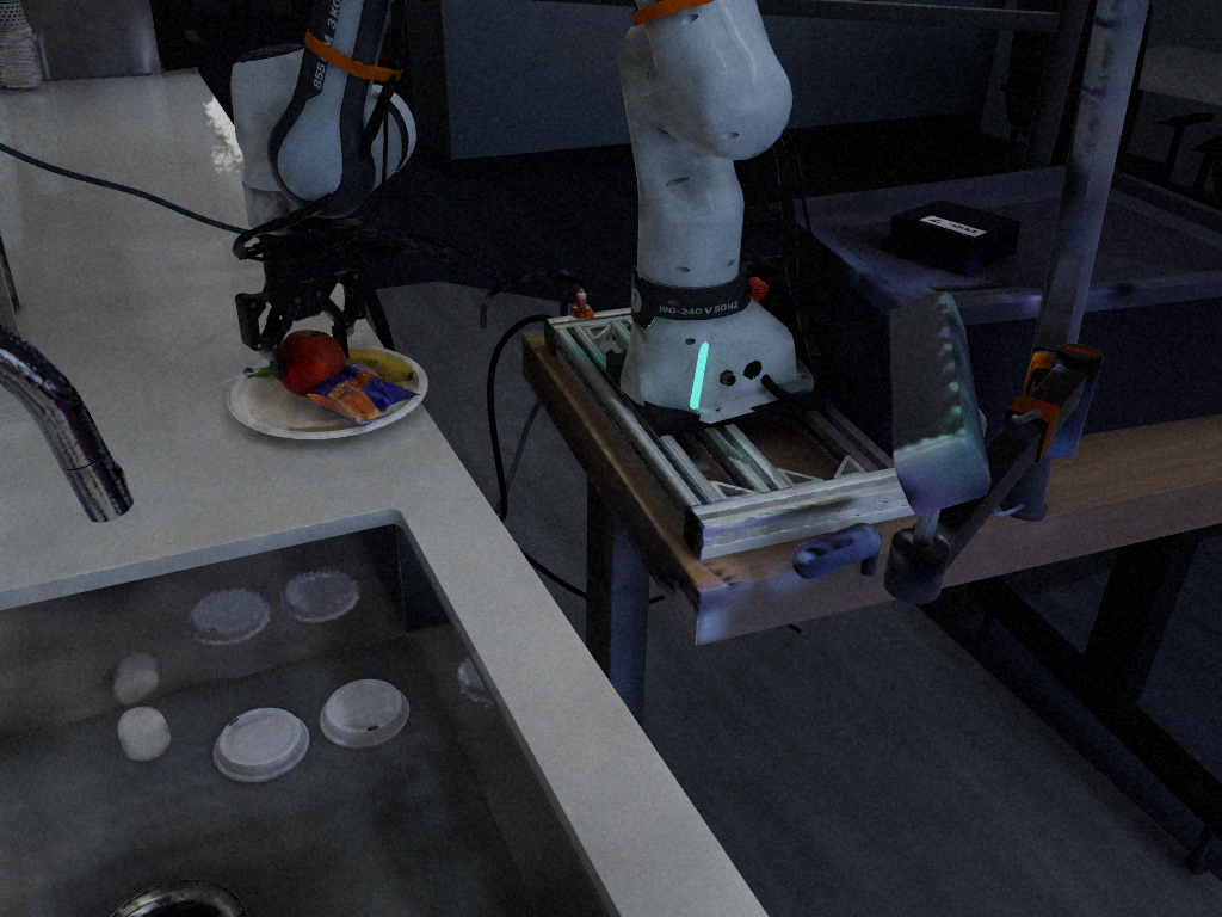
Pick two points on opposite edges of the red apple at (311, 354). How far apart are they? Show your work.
True size ~ 7.0 cm
Opposite edges: (285, 376), (333, 337)
Apparent size = sqrt((333 - 285)**2 + (376 - 337)**2) = 62 px
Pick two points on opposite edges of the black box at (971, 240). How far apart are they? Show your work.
True size ~ 14.8 cm
Opposite edges: (891, 219), (1015, 252)
Apparent size = sqrt((1015 - 891)**2 + (252 - 219)**2) = 128 px
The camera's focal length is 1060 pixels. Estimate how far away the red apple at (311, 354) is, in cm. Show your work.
Depth = focal length * true size / apparent size = 1060 * 7.0 / 62 = 119.7 cm
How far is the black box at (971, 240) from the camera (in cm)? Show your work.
Depth = focal length * true size / apparent size = 1060 * 14.8 / 128 = 122.6 cm
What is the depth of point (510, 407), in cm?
306.9
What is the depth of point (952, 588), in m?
2.41
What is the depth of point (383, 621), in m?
1.14
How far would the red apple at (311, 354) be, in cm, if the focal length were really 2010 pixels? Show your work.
Depth = focal length * true size / apparent size = 2010 * 7.0 / 62 = 226.9 cm
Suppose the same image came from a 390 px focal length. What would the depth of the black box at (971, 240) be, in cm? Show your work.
Depth = focal length * true size / apparent size = 390 * 14.8 / 128 = 45.1 cm
